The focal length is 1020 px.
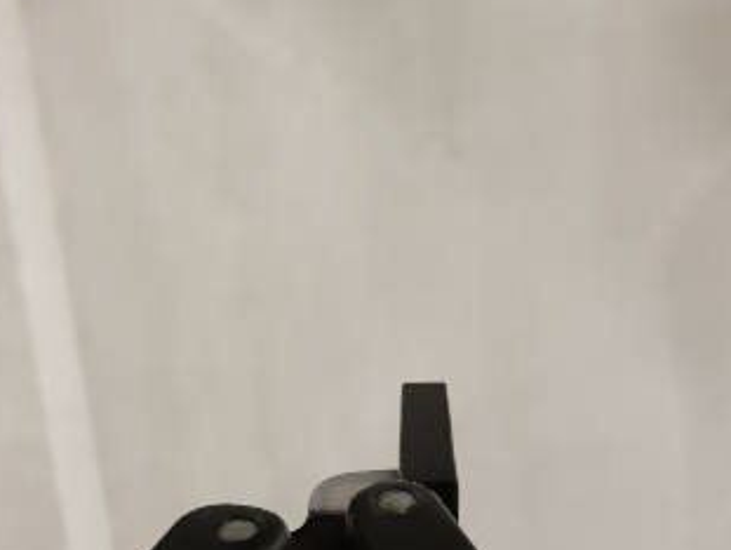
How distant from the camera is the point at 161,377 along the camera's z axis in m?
0.292

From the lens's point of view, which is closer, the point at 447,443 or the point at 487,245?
the point at 447,443

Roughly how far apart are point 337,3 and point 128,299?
0.326 ft

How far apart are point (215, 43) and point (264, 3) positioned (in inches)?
0.68

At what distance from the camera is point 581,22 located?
279 millimetres

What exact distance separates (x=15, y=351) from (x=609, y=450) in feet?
0.558

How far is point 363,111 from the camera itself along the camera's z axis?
0.938 feet

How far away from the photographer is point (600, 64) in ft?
0.922

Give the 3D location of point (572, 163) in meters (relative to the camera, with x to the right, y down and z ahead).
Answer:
(0.058, -0.032, 0.287)

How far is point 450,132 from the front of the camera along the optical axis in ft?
0.939

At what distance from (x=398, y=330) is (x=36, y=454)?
0.105 metres

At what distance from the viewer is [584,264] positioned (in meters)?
0.292

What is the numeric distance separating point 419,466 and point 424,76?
168 millimetres

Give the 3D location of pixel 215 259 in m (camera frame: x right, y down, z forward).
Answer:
(-0.042, -0.004, 0.290)

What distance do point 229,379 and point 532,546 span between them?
103 mm

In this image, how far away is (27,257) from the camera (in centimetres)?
28.0

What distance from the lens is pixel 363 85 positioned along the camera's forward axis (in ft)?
0.933

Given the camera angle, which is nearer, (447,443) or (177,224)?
(447,443)

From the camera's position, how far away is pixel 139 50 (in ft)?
0.923

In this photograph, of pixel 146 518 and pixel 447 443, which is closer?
pixel 447 443

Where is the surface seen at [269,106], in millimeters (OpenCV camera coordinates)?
(-26, -46, 285)
